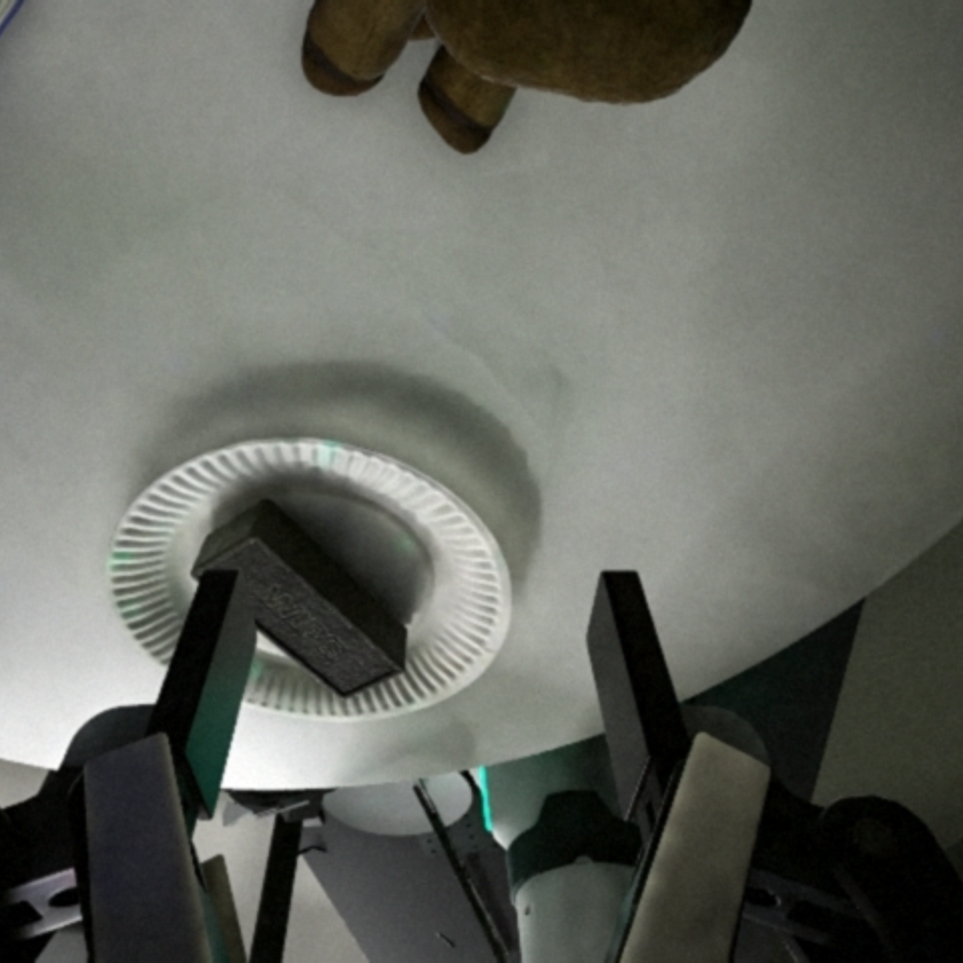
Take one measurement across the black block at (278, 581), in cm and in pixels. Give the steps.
True span ≈ 13.0 cm
Edges: (220, 527), (384, 681)
Span in the image = sqrt((384 - 220)^2 + (681 - 527)^2) = 225 px
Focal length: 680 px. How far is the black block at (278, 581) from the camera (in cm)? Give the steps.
Distance = focal length * true span / span in the image = 680 * 13.0 / 225 = 39.3 cm
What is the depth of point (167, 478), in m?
0.333
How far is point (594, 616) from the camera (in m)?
0.134
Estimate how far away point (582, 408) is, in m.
0.333
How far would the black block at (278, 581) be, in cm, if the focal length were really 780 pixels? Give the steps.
Distance = focal length * true span / span in the image = 780 * 13.0 / 225 = 45.1 cm
